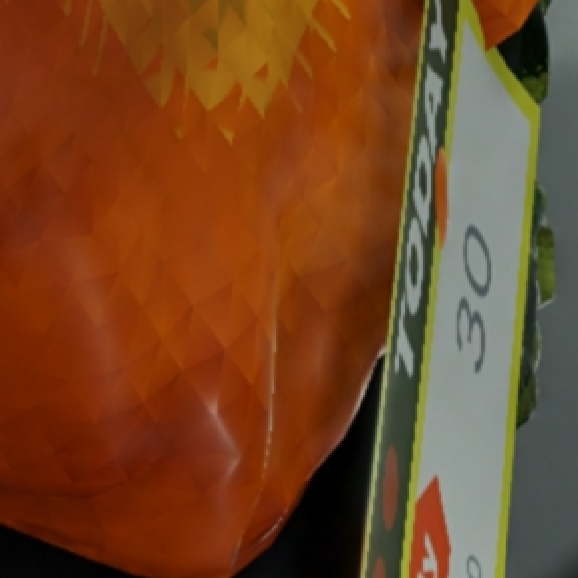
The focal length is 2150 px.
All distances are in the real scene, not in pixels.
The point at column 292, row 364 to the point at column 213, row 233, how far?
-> 2.3 centimeters
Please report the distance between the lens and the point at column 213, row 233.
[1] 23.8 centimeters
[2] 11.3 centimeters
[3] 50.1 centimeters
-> [1] 23.8 centimeters
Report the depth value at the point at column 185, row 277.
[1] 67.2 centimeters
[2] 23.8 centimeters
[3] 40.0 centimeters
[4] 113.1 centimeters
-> [2] 23.8 centimeters
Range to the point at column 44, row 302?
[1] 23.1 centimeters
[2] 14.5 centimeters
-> [1] 23.1 centimeters
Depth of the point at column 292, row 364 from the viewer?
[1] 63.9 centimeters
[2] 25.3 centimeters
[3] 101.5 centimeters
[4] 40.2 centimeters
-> [2] 25.3 centimeters
